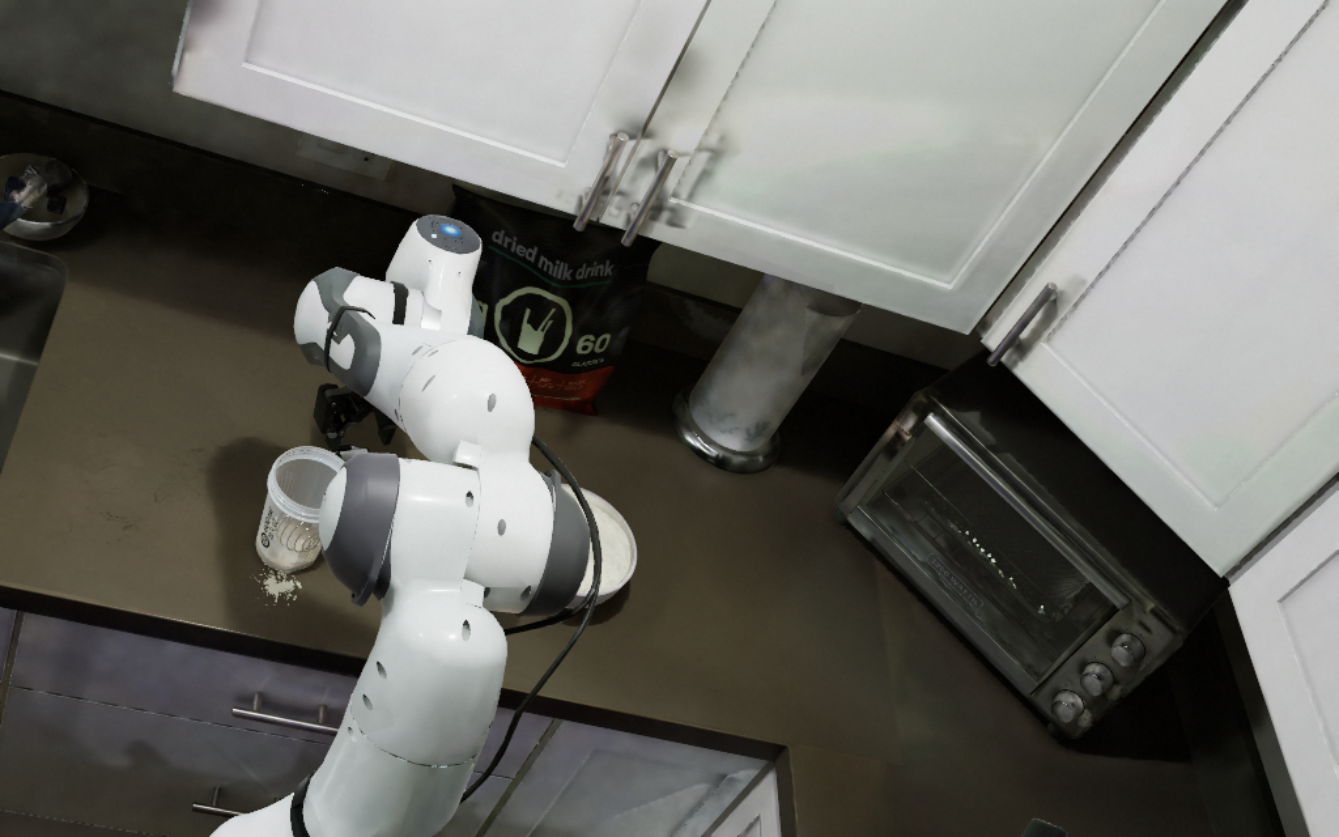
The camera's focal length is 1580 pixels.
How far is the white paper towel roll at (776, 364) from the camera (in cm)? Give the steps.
Real span ≈ 12.7 cm
Endpoints: (728, 332), (807, 384)
Span in pixels = √((807 − 728)² + (384 − 332)²) = 95 px
Distance from the camera = focal length × real span / span in pixels = 1580 × 12.7 / 95 = 211.2 cm
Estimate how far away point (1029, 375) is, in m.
1.81
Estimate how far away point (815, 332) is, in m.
2.01
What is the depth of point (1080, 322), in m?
1.75
